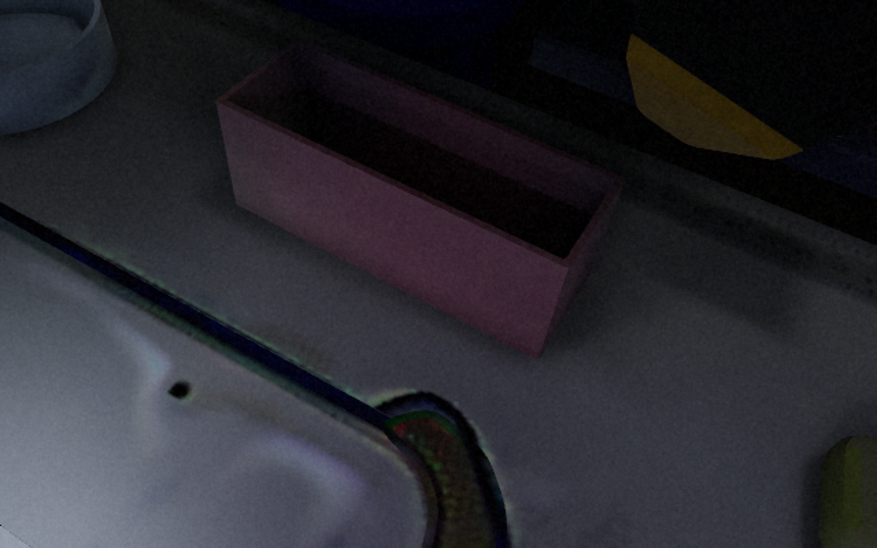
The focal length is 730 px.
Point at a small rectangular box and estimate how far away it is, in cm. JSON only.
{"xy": [518, 254], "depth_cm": 15.6}
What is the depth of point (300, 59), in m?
0.20
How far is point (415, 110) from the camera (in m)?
0.19
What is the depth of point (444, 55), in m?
0.94
